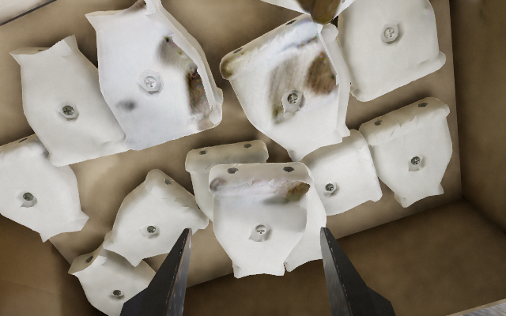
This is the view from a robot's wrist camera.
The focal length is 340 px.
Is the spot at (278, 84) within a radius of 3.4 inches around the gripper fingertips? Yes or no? yes
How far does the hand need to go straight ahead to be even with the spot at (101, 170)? approximately 4.1 centimeters
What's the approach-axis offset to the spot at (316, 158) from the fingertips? approximately 3.6 centimeters
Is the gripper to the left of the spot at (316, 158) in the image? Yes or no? yes
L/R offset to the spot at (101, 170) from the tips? left: 7.2 centimeters
